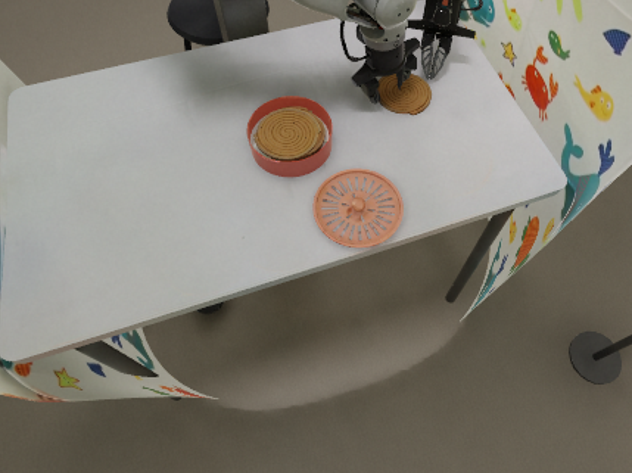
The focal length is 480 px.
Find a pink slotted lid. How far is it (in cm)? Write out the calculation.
Pixel: (361, 208)
Endpoints: (312, 207), (403, 207)
Apparent span = 403 - 312 = 91 px
Real span: about 16.3 cm
Depth = focal length * real span / apparent span = 480 * 16.3 / 91 = 86.0 cm
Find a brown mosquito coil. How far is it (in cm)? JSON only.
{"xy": [285, 136], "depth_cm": 89.0}
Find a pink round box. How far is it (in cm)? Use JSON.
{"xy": [301, 165], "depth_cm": 86.4}
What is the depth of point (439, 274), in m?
1.607
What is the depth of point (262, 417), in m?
1.356
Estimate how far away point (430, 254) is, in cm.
164.4
